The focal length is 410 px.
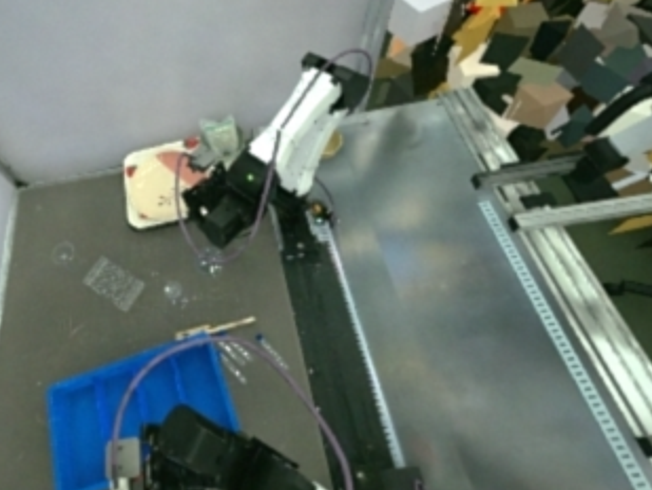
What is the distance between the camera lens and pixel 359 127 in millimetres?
1188

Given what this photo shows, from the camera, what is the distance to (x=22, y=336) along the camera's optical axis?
0.839 meters

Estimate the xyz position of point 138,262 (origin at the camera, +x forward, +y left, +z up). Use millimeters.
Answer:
(953, 467, -52)

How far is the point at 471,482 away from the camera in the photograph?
2.917 ft

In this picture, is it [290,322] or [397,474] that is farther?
[290,322]

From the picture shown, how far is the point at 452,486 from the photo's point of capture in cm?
88.1

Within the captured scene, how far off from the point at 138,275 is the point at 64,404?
1.038 ft

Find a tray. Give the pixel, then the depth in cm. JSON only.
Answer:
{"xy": [184, 144], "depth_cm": 109.2}

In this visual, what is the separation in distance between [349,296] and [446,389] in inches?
9.17

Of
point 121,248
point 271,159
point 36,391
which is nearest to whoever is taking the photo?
point 271,159

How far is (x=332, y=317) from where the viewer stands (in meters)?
0.965

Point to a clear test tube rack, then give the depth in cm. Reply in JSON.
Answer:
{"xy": [102, 267], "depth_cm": 90.1}

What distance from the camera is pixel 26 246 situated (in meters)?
0.924

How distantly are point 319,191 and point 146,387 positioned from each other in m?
0.618

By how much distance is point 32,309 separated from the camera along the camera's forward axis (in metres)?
0.866

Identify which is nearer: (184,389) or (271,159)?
(271,159)

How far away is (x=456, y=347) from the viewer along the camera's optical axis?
981 millimetres

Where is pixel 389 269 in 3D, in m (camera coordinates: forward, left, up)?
(1.030, -0.113, -0.048)

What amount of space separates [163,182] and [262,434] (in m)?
0.633
